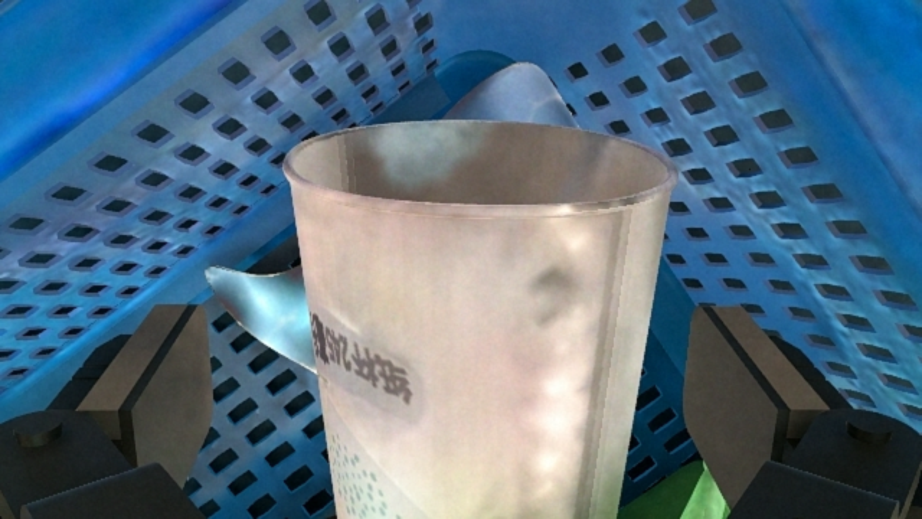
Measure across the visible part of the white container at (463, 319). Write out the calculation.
True size ~ 6.0 cm
Endpoints: (310, 319), (649, 319)
Apparent size = 649 - 310 = 339 px
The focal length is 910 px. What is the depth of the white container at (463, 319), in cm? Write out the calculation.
Depth = focal length * true size / apparent size = 910 * 6.0 / 339 = 16.1 cm
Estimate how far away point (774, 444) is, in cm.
11.4
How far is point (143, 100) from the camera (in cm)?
12.3
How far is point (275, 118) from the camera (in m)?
0.17
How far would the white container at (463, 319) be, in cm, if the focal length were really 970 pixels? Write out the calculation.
Depth = focal length * true size / apparent size = 970 * 6.0 / 339 = 17.2 cm
